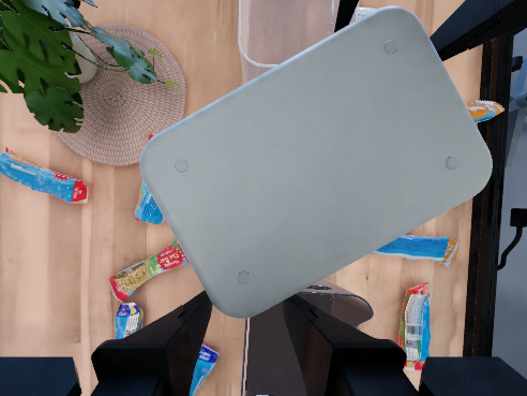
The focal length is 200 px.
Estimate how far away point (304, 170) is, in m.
0.113
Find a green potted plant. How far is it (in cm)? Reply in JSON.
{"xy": [58, 58], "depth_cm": 19.2}
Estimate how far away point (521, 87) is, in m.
1.037
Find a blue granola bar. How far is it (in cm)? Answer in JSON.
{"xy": [61, 188], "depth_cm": 27.2}
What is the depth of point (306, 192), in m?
0.113
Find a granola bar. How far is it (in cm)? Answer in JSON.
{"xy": [147, 267], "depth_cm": 27.4}
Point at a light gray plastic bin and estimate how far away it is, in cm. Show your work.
Location: (355, 123)
Edges: (175, 239), (455, 86)
Size in the image = √((455 − 175)² + (239 − 86)²) = 319 px
Real size ≈ 17.6 cm
Distance from the camera = focal length × real size ÷ size in the image = 200 × 17.6 ÷ 319 = 11.0 cm
